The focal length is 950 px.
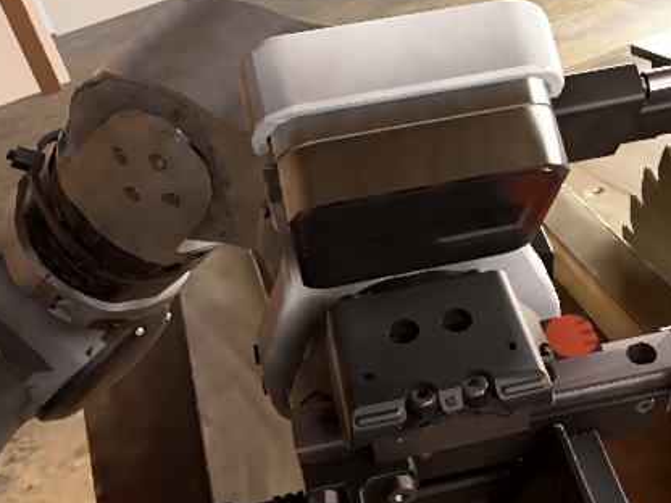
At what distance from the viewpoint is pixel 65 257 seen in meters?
0.31

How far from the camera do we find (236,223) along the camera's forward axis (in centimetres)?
26.8

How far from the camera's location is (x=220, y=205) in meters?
0.27

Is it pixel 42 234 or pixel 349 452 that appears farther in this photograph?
pixel 42 234

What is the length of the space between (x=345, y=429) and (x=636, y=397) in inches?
2.18

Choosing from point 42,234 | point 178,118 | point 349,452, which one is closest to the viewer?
point 349,452

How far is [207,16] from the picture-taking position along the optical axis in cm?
26.8

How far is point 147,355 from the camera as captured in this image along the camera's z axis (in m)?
0.69

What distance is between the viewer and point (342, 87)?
0.13m

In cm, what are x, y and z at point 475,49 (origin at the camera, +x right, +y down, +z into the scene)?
(2.0, -2.9, 13.6)

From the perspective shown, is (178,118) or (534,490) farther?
(178,118)

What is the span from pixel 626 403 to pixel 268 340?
7.3 centimetres

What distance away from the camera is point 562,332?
0.589 feet

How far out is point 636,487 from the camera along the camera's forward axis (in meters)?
0.45

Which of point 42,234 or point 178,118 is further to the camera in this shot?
point 42,234

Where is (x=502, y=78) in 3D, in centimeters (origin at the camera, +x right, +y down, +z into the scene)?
(2.4, -2.5, 13.5)

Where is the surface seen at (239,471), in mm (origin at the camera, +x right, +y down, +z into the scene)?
(-49, 113, 495)

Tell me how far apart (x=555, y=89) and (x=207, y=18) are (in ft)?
0.48

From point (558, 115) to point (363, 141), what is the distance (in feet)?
0.11

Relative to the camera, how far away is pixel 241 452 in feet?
1.67

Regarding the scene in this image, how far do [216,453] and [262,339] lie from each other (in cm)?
32.7

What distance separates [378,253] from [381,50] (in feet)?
0.12

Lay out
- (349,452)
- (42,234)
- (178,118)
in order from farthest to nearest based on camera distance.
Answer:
(42,234) → (178,118) → (349,452)
